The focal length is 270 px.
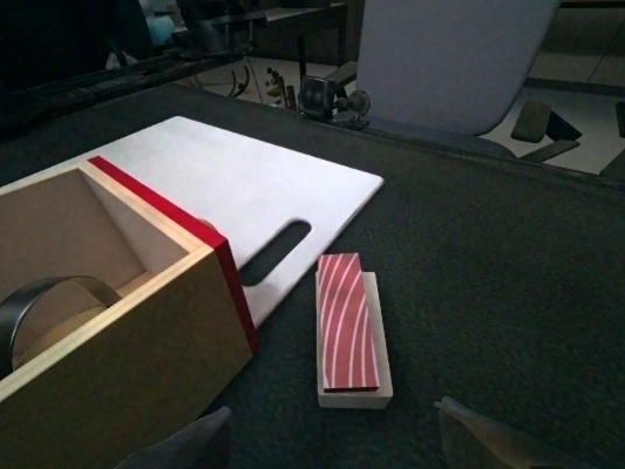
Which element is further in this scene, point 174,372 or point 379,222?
point 379,222

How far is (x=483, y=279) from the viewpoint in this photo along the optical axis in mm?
186

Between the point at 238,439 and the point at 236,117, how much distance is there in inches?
16.54

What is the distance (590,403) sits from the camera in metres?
0.133

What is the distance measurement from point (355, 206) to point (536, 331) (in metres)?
0.149

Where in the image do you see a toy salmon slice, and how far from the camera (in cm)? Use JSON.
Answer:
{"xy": [340, 331], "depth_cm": 12.9}

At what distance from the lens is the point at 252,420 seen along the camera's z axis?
13.4 centimetres

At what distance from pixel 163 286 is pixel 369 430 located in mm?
118

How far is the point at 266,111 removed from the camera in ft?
1.424

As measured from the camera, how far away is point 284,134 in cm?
37.0

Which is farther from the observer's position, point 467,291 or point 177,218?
point 467,291

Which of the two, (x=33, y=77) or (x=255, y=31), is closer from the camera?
(x=255, y=31)

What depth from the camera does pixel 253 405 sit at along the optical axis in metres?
0.138

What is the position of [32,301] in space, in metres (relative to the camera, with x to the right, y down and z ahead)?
(-0.093, 0.022, 0.087)

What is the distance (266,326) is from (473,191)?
8.92 inches

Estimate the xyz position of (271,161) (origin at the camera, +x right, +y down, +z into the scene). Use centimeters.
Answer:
(-4.8, -8.5, 30.7)

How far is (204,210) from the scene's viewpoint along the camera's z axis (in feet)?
0.814

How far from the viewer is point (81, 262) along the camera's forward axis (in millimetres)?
155
